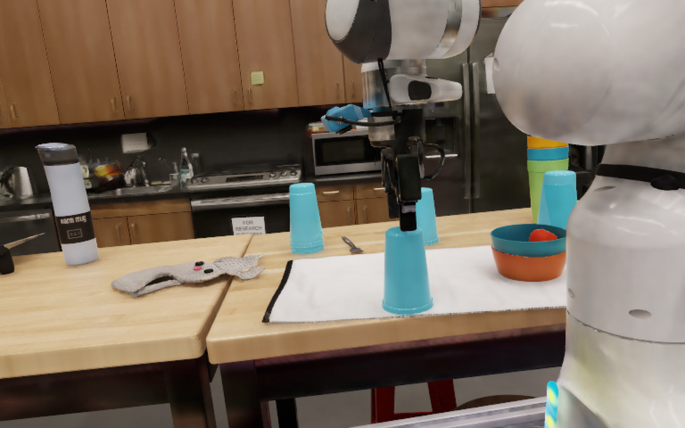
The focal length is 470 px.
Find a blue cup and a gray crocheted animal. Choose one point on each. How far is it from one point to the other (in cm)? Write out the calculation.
Blue cup: at (412, 297), depth ≈ 65.3 cm
Gray crocheted animal: at (224, 266), depth ≈ 95.1 cm
Difference across the image ≈ 33.8 cm
Depth difference = 95.1 − 65.3 = 29.8 cm
Total distance = √(difference across the image² + depth difference²) = √(33.8² + 29.8²) = 45.1 cm
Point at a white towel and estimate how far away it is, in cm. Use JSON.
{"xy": [299, 292], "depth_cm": 77.3}
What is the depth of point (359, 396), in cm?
220.1
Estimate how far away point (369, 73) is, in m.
0.61
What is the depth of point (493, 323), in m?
0.67
